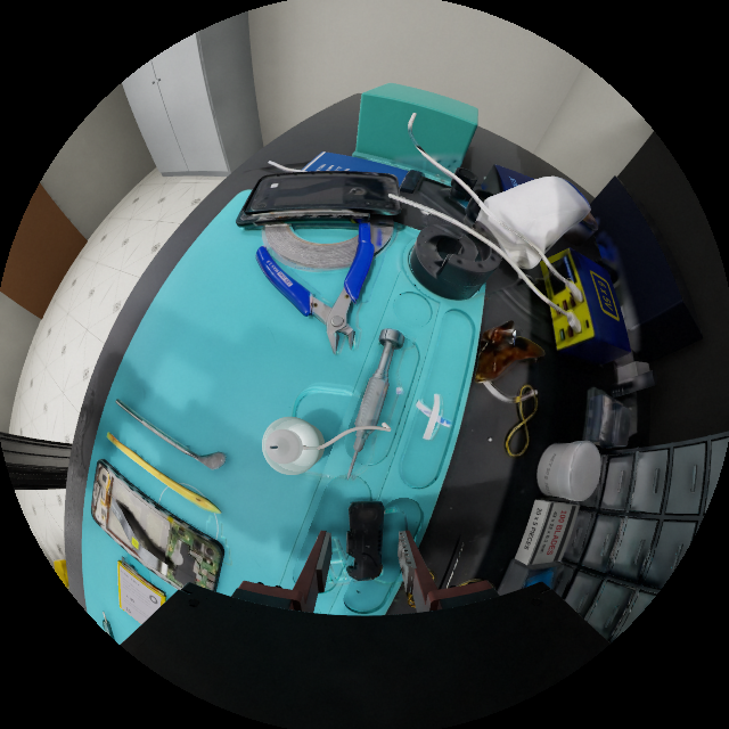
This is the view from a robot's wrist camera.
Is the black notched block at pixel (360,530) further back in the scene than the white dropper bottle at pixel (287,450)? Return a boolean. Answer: True
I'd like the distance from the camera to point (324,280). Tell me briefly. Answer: Its depth is about 21.6cm.
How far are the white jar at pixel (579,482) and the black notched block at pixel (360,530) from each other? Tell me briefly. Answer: Roughly 17.9cm.
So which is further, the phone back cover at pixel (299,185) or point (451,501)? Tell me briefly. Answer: The phone back cover at pixel (299,185) is farther.
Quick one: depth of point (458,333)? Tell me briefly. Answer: 21.4cm.
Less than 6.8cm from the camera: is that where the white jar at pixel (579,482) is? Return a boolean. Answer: False
